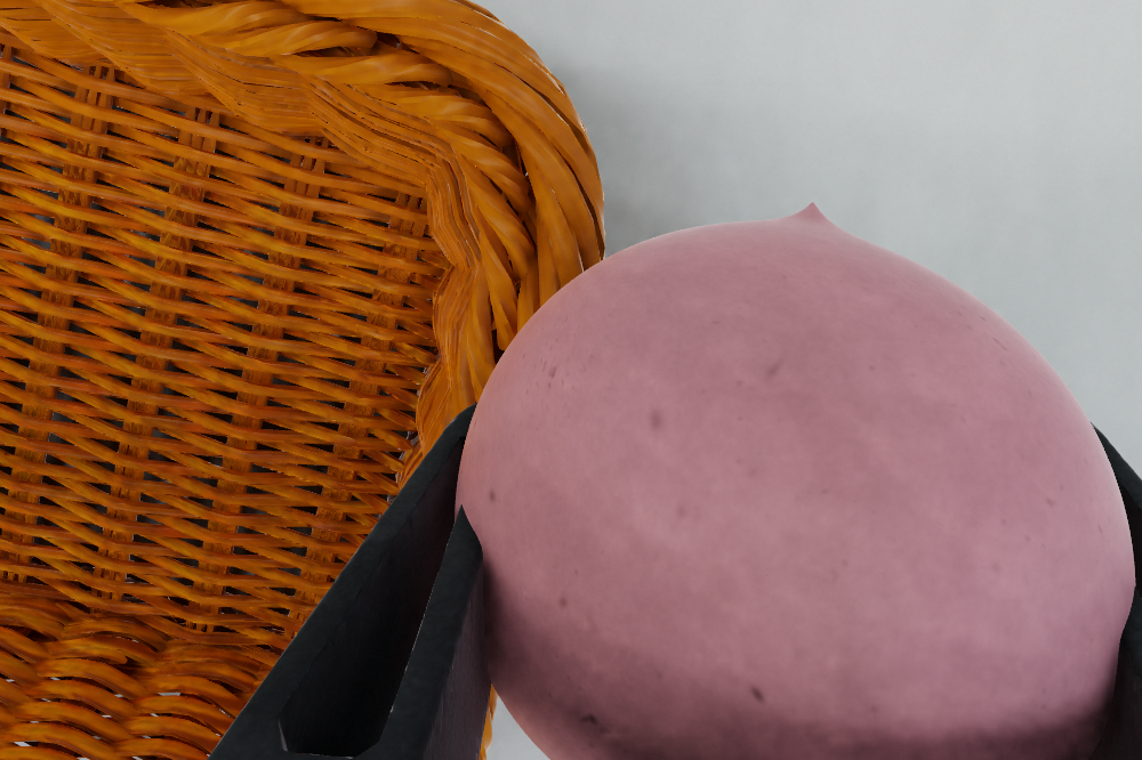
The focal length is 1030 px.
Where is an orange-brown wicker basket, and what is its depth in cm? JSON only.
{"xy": [346, 91], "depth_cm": 16.2}
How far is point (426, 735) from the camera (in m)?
0.08
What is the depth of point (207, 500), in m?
0.25
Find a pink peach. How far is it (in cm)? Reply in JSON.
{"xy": [830, 515], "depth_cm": 7.8}
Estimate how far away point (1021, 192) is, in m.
0.22
